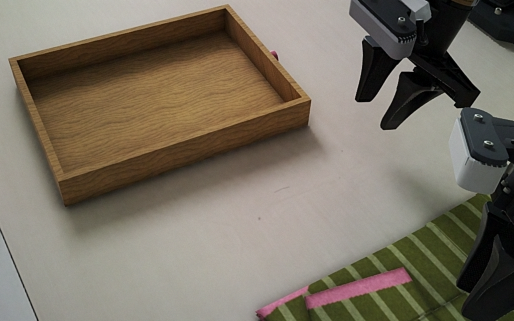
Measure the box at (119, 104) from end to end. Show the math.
Physical span ≈ 29.6 cm
Endpoints: (35, 133), (275, 51)
Span in pixels = sqrt((275 - 35)^2 + (133 - 51)^2) = 254 px
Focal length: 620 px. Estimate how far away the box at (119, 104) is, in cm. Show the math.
Depth = focal length * physical span / span in pixels = 620 * 29.6 / 254 = 72.3 cm
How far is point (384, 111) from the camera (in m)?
0.752
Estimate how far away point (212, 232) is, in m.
0.615
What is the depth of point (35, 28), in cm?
83.8
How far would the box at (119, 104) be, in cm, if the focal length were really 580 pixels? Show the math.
Depth = focal length * physical span / span in pixels = 580 * 29.6 / 254 = 67.6 cm
